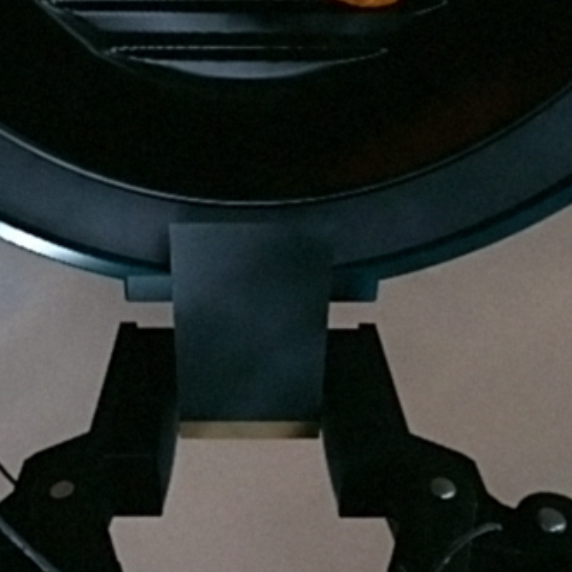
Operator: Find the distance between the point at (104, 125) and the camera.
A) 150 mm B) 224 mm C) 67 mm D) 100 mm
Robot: A) 150 mm
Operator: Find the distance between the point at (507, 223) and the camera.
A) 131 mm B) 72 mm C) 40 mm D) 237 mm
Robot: A) 131 mm
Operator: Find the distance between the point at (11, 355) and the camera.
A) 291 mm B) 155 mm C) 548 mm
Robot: A) 291 mm
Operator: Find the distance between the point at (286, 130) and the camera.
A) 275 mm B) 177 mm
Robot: B) 177 mm
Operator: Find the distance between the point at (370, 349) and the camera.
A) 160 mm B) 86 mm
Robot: A) 160 mm
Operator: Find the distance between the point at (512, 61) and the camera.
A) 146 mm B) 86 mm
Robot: A) 146 mm
